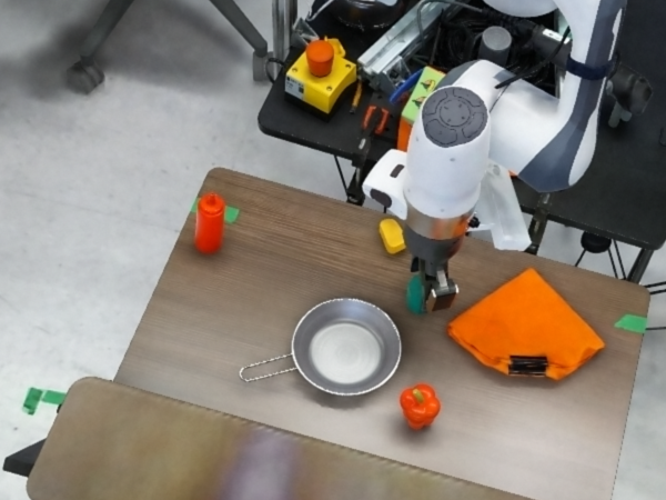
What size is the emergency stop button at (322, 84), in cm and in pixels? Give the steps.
Real size ≈ 9.5 cm
Endpoints: (292, 60), (345, 103)
Apparent size = √((345 − 292)² + (103 − 60)²) = 68 px
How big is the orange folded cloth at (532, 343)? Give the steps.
Real size ≈ 14.9 cm
Endpoints: (486, 296), (563, 376)
Apparent size = √((563 − 486)² + (376 − 296)²) = 111 px
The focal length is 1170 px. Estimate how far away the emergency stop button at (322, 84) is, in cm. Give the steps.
Depth = focal length × real size / apparent size = 1170 × 9.5 / 68 = 163.5 cm
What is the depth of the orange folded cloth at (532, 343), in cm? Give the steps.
Depth = focal length × real size / apparent size = 1170 × 14.9 / 111 = 157.1 cm
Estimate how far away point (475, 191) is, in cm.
130.4
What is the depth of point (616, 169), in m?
1.69
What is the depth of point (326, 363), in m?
1.49
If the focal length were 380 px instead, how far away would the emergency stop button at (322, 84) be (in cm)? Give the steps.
Depth = focal length × real size / apparent size = 380 × 9.5 / 68 = 53.1 cm
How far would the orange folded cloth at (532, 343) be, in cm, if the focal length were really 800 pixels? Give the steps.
Depth = focal length × real size / apparent size = 800 × 14.9 / 111 = 107.4 cm
